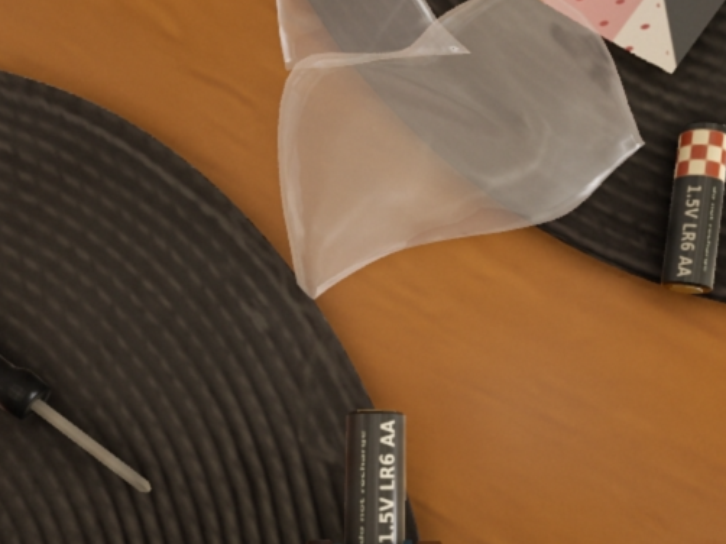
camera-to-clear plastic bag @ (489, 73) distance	23.3 centimeters
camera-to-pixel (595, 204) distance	23.2 centimeters
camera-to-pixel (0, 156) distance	24.8 centimeters
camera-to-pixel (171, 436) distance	23.0 centimeters
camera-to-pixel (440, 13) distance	24.7 centimeters
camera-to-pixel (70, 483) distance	23.0 centimeters
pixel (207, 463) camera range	22.8 centimeters
